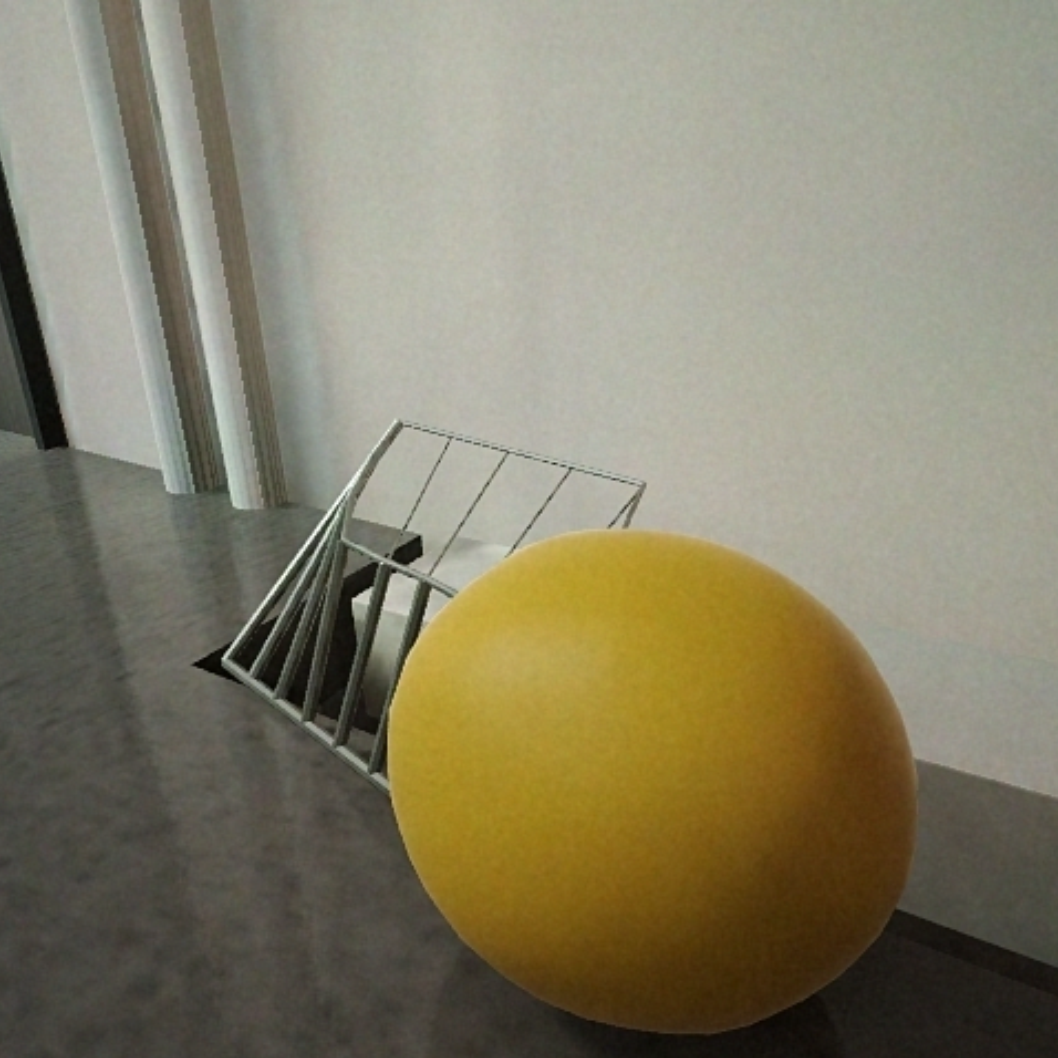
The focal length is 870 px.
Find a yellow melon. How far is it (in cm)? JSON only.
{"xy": [640, 831], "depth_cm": 10.1}
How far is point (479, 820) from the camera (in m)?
0.11
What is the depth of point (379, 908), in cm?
16.2
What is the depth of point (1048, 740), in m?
0.21
